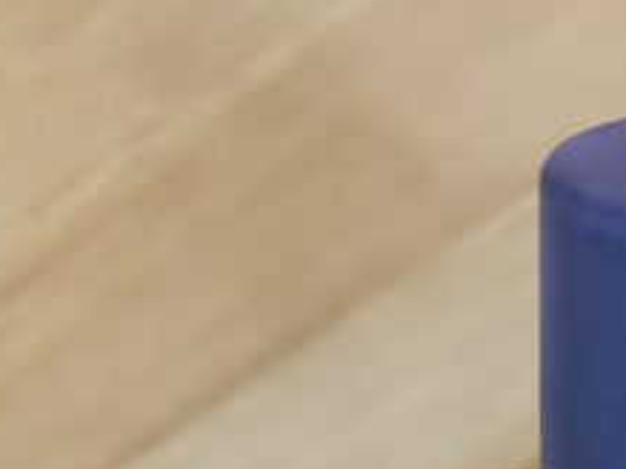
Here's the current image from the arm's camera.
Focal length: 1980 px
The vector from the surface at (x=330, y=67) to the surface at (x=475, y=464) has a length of five centimetres.
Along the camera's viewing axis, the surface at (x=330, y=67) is twenty-one centimetres out.
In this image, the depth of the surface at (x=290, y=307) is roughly twenty-two centimetres.
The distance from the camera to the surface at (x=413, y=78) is twenty-one centimetres.
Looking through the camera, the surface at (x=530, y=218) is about twenty-two centimetres away.
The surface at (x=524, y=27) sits twenty-one centimetres from the camera.
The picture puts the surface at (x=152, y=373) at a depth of twenty-two centimetres.
